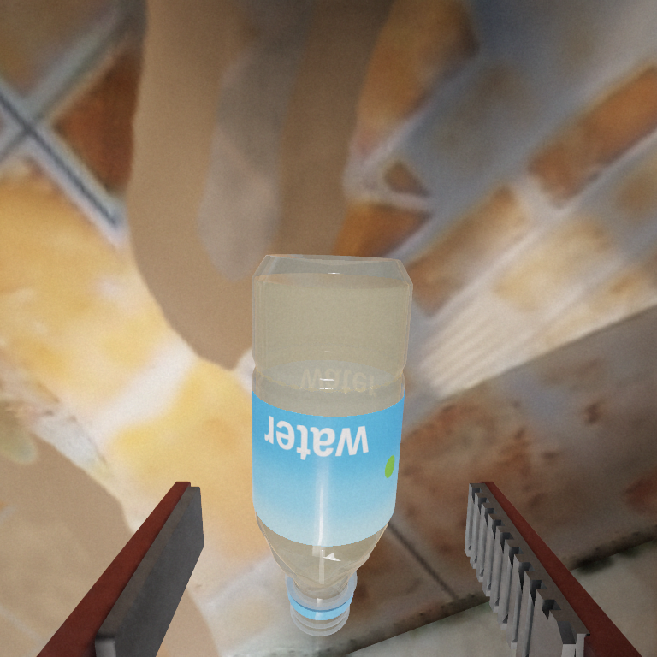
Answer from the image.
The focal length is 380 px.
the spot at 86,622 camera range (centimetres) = 6
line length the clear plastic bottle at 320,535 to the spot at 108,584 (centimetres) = 7
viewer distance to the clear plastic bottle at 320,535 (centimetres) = 13
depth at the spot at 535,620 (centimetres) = 7
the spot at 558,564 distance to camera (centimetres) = 7
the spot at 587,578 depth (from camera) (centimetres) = 19
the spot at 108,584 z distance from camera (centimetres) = 7
